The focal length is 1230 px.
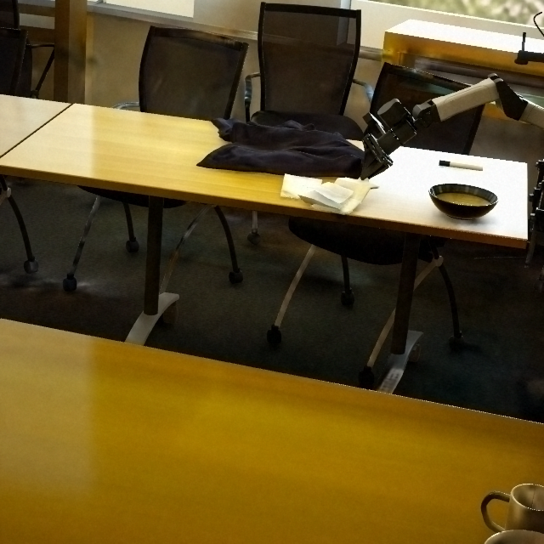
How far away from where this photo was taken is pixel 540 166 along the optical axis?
378.7 centimetres

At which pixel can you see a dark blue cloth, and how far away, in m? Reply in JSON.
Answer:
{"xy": [338, 154], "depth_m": 3.808}

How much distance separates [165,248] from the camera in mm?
5104

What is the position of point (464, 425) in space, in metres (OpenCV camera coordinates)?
(0.365, 0.291, 2.337)

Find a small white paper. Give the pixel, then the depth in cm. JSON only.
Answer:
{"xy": [333, 192], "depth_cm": 352.2}

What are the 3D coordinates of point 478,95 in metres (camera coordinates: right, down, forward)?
(0.593, -0.505, 3.528)

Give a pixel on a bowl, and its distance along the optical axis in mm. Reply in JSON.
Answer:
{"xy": [455, 199], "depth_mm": 3592}

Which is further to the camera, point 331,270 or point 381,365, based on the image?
point 331,270

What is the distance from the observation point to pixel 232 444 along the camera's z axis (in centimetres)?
220.2

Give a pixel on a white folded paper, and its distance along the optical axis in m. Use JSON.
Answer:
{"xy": [351, 183], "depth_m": 3.555}

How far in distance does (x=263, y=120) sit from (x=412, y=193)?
1683mm

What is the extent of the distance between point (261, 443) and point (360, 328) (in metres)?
2.342

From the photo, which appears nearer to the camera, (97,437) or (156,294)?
(97,437)

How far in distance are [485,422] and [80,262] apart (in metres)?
2.811

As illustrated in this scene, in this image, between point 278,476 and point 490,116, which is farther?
point 490,116

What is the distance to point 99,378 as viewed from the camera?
2388mm

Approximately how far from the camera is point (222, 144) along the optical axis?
13.106 feet

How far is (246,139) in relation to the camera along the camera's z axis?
12.855 feet

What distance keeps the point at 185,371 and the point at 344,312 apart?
88.49 inches

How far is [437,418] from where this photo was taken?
2.353 metres

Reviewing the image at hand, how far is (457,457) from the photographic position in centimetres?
222.4
